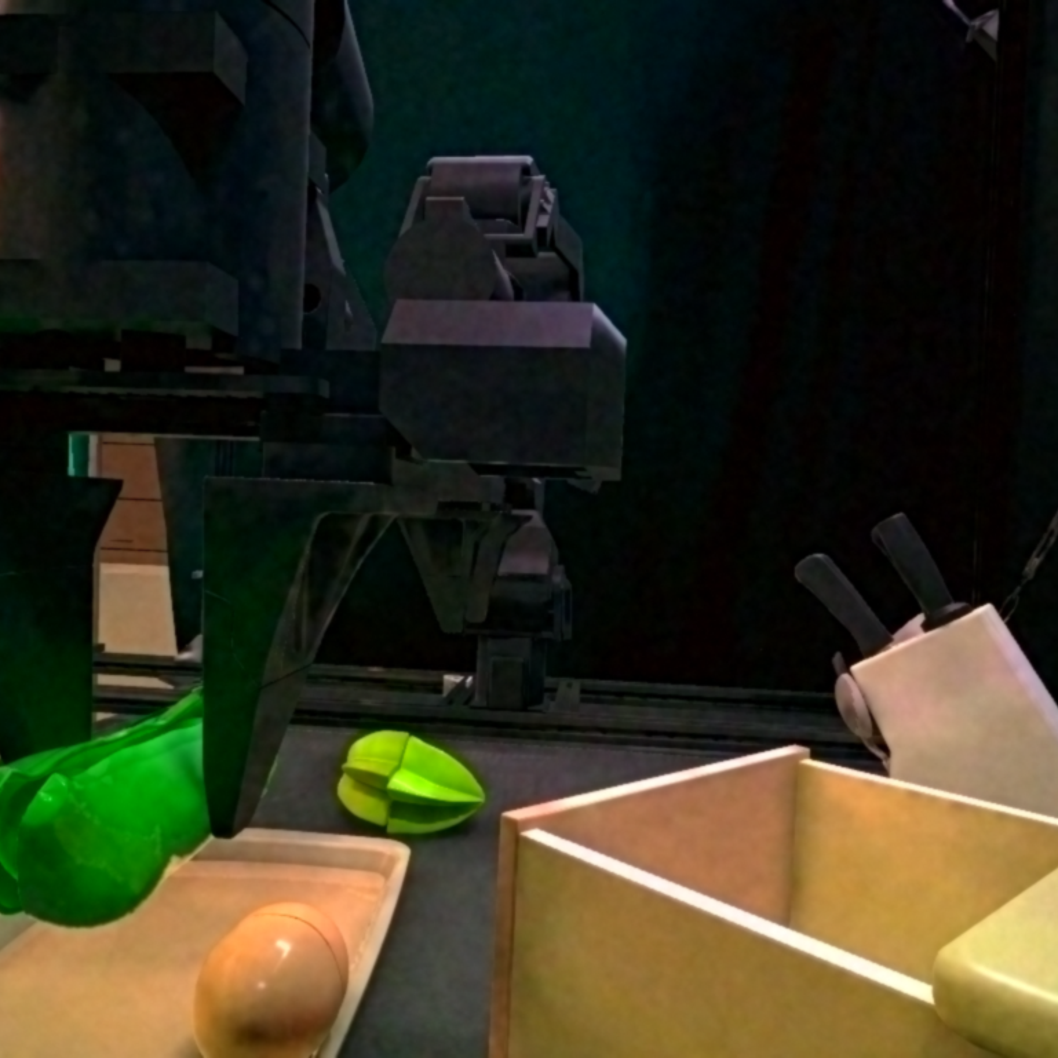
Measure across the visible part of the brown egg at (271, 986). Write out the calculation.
True span ≈ 4.1 cm
Edge pixels: (195, 986), (341, 986)
Span in pixels = 341 - 195 = 146 px
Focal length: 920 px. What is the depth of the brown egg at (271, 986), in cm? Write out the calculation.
Distance from the camera = focal length · true span / span in pixels = 920 · 4.1 / 146 = 25.8 cm
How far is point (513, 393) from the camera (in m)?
0.14
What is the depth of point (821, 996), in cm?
14.0
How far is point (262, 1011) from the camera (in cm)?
24.7
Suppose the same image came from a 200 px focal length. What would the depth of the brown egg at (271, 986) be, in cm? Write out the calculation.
Distance from the camera = focal length · true span / span in pixels = 200 · 4.1 / 146 = 5.6 cm
